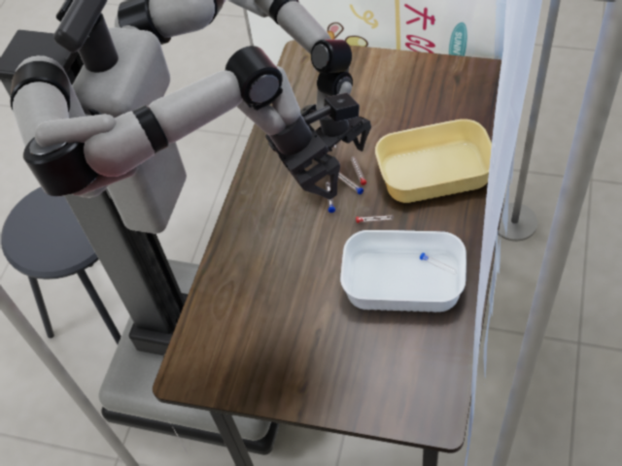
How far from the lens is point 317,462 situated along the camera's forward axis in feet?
7.457

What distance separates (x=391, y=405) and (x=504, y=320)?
3.260 ft

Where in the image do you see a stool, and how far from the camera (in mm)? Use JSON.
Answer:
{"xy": [61, 244], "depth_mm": 2193}

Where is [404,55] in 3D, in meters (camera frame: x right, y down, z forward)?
(0.232, -0.438, 2.076)

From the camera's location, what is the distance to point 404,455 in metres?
2.261

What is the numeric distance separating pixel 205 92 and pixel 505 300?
1.600 meters

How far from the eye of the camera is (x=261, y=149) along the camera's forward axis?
194.6 cm

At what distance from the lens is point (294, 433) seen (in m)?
2.325

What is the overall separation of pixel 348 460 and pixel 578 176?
1.698 m

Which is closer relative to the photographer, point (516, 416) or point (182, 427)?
point (516, 416)

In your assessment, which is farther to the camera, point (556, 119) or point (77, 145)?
point (556, 119)

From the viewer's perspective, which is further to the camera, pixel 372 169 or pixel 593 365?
pixel 593 365

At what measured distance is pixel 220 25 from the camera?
3305 mm

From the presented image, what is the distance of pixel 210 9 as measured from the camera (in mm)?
1506

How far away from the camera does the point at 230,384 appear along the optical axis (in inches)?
63.63

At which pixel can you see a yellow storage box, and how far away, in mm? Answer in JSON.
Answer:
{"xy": [445, 168], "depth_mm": 1863}

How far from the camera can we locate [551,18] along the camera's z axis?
195.6cm

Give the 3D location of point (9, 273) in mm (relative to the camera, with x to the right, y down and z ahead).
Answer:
(-978, 131, 2723)

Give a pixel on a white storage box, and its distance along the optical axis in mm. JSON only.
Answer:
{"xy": [393, 259], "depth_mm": 1740}

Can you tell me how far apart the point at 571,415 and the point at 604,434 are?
0.315ft
